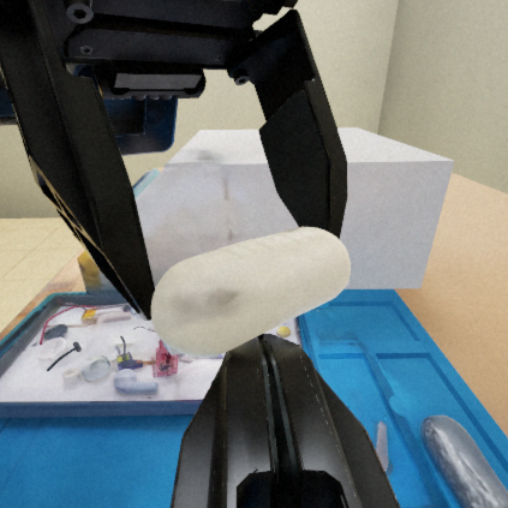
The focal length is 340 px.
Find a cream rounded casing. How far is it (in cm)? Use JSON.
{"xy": [262, 276], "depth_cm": 7.5}
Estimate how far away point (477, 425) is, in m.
0.175
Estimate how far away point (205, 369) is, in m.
0.208
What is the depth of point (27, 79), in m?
0.070
